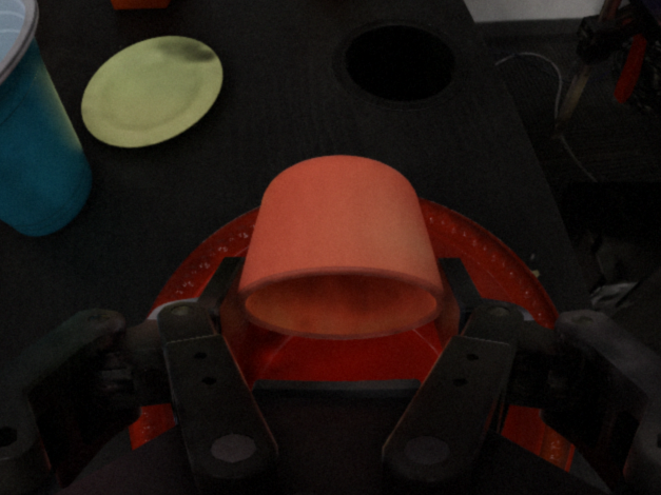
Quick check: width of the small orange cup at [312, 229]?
about 4.9 centimeters
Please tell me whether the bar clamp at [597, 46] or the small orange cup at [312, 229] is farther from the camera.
the bar clamp
